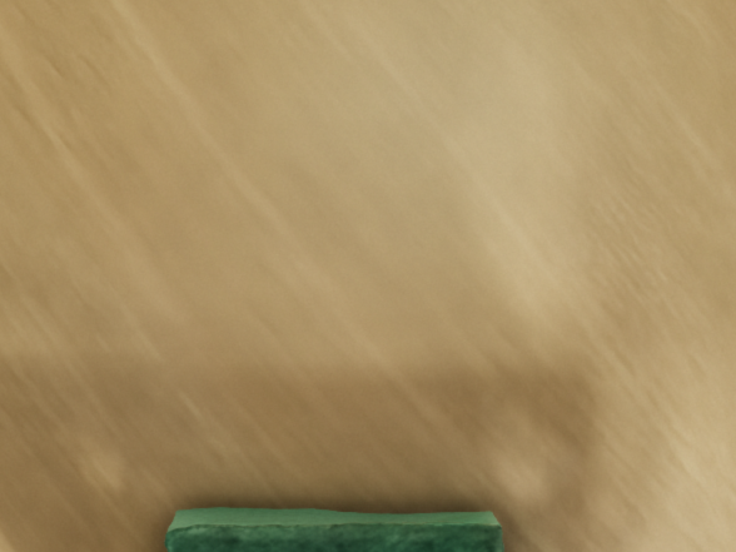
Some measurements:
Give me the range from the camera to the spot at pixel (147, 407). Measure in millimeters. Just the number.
146

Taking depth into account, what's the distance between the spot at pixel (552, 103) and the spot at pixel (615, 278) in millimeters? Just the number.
36

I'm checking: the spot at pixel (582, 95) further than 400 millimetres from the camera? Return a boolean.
false

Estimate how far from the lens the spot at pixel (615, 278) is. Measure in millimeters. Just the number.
144

